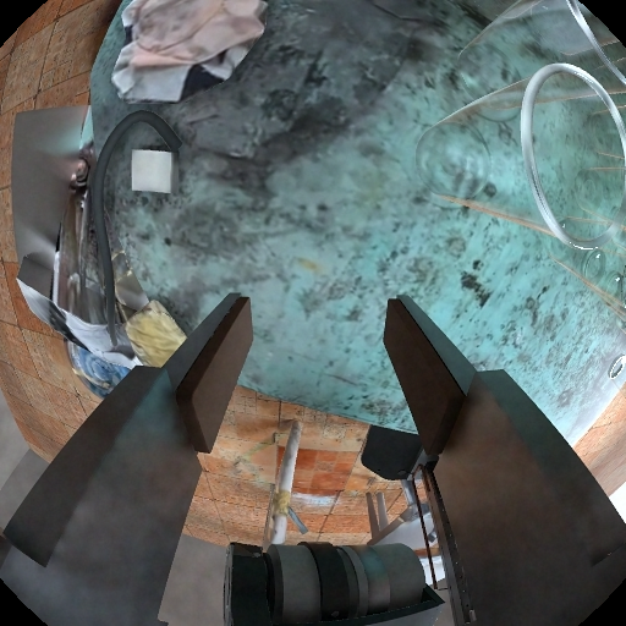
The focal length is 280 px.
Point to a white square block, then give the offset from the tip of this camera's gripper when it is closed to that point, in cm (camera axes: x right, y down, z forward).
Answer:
(152, 177), offset (-12.7, -10.7, 9.2)

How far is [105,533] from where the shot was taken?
1.8cm

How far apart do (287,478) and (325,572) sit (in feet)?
2.702

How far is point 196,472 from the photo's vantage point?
0.148 ft

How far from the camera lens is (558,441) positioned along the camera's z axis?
23 millimetres

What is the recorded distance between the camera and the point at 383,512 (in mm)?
1257

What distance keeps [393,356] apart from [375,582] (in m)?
0.185

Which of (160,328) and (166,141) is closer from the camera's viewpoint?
(166,141)

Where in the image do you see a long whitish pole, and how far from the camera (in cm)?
(281, 508), 73.2 cm

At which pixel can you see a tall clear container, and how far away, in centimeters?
[577, 136], 7.8 centimeters

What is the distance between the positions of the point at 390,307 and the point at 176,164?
0.660ft

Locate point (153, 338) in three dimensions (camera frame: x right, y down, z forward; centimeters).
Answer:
(-14.6, 2.3, 23.0)

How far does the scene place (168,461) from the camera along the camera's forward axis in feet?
0.117

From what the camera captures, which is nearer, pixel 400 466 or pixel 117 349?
pixel 117 349

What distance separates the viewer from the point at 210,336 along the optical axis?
58 mm

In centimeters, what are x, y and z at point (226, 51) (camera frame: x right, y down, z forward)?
(-6.3, -19.1, 13.7)

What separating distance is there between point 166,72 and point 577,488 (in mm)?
283

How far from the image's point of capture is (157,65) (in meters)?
0.138

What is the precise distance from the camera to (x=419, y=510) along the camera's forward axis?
2.063 feet

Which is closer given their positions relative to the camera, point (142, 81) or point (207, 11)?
point (207, 11)
